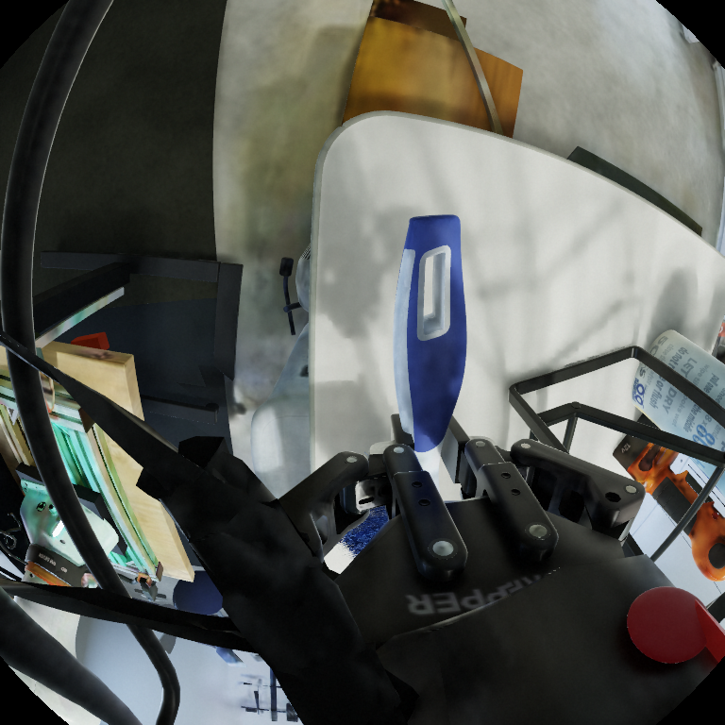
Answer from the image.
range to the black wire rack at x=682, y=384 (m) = 0.194
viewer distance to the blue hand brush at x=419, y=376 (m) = 0.121
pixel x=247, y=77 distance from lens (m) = 0.694
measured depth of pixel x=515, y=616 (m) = 0.030
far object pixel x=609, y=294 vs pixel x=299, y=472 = pixel x=299, y=472
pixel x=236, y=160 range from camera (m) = 0.828
